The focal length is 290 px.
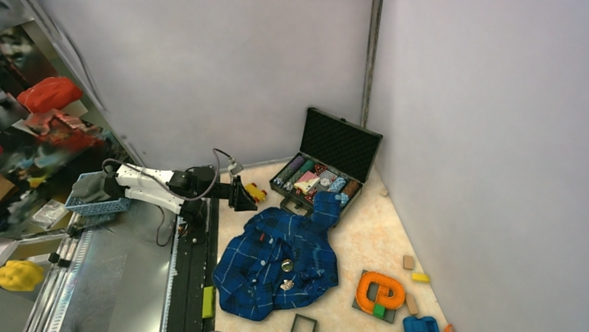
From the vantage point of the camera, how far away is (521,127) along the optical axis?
0.485 meters

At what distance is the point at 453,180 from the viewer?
0.708 m

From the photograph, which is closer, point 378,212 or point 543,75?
point 543,75

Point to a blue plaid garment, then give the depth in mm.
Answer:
(260,279), 975 mm

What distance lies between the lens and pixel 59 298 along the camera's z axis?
1.028 metres

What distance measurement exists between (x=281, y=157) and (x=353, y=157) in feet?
1.297

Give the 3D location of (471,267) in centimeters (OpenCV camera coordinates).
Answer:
(42.7, 24.5, 69.8)

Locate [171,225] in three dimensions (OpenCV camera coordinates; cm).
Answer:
(-50.9, 24.3, 119.1)

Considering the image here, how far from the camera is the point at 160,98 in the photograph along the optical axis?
3.599ft

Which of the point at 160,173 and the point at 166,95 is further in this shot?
the point at 166,95

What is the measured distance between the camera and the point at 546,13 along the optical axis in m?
0.410

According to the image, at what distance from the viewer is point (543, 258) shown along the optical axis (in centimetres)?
48.6

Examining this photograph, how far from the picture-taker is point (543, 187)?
0.463 meters

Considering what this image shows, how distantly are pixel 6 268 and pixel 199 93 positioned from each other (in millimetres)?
903

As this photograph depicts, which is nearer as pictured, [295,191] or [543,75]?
[543,75]

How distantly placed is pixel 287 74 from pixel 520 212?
844mm

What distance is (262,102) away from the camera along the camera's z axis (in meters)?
1.175

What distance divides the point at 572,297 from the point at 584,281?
0.041 meters
